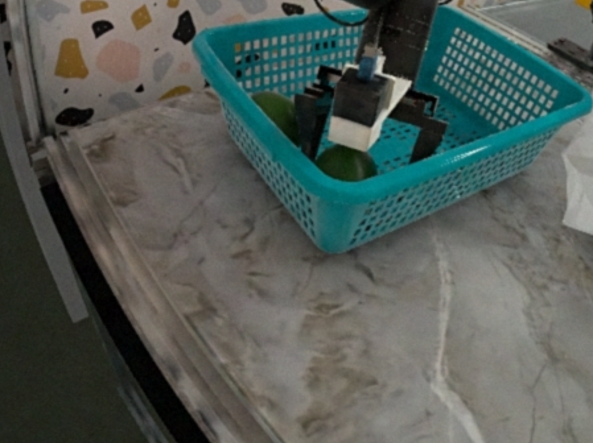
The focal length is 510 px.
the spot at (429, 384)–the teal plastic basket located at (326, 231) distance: 13.6 cm
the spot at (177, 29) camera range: 58.4 cm
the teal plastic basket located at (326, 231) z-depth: 38.7 cm
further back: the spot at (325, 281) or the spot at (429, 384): the spot at (325, 281)
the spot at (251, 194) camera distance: 46.6 cm
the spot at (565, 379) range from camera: 34.4 cm
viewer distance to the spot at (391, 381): 34.3 cm
